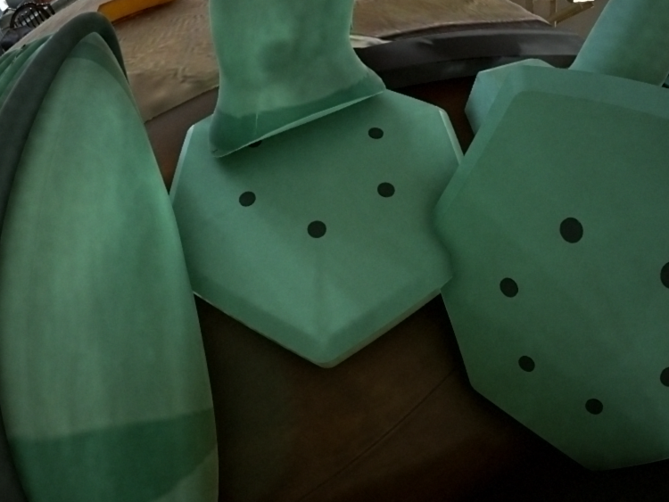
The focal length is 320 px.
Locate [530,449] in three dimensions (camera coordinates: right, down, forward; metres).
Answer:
(0.074, 0.075, 0.086)

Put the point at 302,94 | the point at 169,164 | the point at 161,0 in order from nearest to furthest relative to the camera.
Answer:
1. the point at 302,94
2. the point at 169,164
3. the point at 161,0

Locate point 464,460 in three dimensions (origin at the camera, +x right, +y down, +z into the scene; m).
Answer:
(0.045, 0.073, 0.086)

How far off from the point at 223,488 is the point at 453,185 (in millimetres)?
119

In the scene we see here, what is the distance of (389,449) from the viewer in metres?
0.089

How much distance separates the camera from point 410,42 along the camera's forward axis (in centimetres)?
15.4

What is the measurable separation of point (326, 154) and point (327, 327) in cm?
5.4

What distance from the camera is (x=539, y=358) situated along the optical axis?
6.6 cm

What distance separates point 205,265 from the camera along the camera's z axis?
0.082 metres

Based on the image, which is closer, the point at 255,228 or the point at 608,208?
the point at 608,208

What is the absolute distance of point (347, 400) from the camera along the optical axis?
3.78 inches

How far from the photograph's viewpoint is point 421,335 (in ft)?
0.344

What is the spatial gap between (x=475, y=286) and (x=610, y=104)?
0.183 ft

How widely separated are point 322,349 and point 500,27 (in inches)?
11.85

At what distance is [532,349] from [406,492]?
0.064 m

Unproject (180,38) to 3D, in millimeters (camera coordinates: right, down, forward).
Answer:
(-120, -166, 187)

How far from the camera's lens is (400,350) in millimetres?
103

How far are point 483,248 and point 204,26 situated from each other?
259 mm

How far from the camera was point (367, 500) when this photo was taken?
0.082 m

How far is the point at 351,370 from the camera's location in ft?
0.329

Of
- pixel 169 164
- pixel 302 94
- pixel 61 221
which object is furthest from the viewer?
pixel 169 164

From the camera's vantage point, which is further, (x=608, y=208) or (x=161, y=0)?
(x=161, y=0)

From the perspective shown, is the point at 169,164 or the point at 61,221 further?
the point at 169,164
